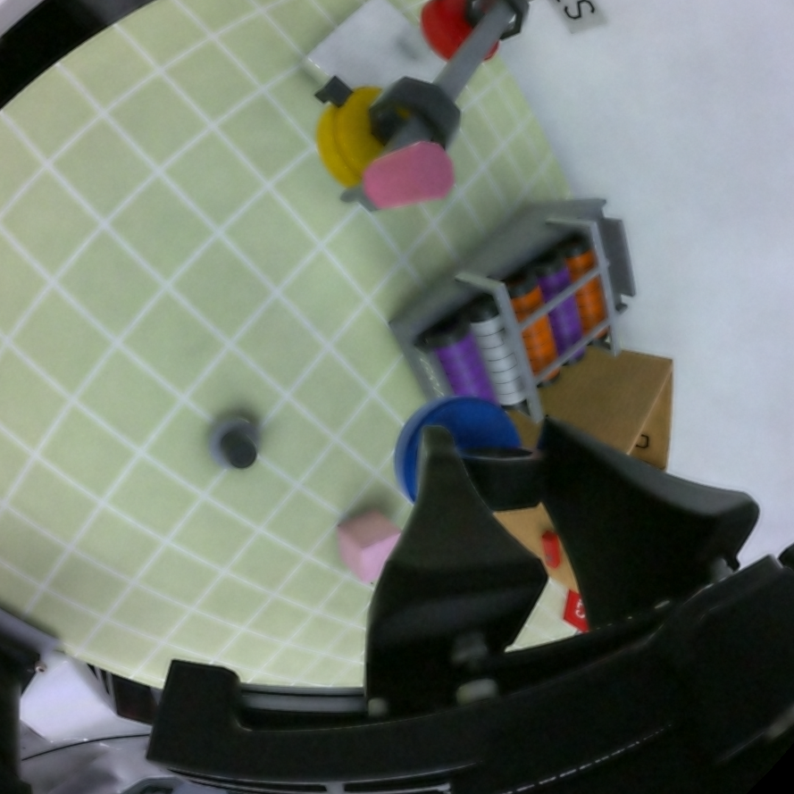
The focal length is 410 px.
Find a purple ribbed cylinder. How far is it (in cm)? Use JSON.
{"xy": [472, 370], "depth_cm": 24.5}
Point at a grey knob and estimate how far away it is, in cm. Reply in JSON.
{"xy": [225, 443], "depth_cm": 20.8}
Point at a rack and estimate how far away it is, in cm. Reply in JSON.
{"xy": [525, 237], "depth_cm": 26.8}
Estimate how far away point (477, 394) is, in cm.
25.3
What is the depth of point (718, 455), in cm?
44.0
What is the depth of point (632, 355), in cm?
31.7
